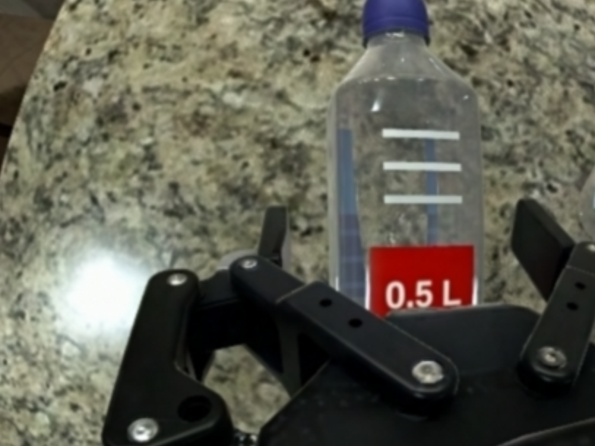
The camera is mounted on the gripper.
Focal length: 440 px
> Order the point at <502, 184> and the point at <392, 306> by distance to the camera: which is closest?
point at <392, 306>
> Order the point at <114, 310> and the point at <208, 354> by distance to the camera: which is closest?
point at <208, 354>
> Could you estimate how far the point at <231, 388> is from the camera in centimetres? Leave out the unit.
21.7
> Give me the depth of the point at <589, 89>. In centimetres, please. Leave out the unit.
20.8
